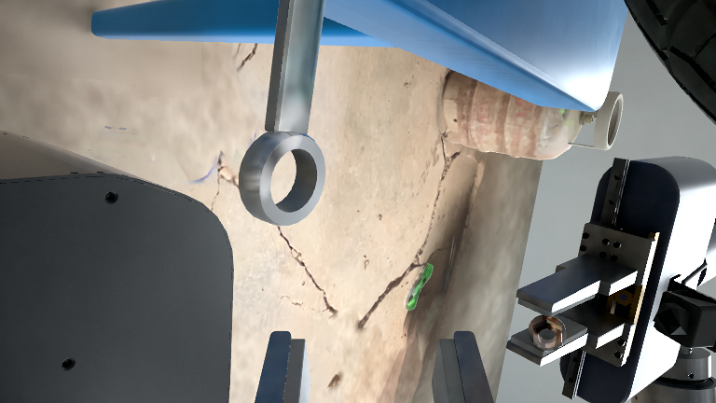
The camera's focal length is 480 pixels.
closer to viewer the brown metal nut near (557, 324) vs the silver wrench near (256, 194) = The silver wrench
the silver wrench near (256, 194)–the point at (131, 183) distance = 40.5 centimetres
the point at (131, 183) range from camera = 46.3 centimetres
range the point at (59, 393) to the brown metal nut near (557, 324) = 45.4 centimetres
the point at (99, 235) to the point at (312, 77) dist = 41.0 centimetres
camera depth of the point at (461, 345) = 9.9 centimetres
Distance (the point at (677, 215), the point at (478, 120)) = 138.7 centimetres
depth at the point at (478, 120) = 161.1 centimetres
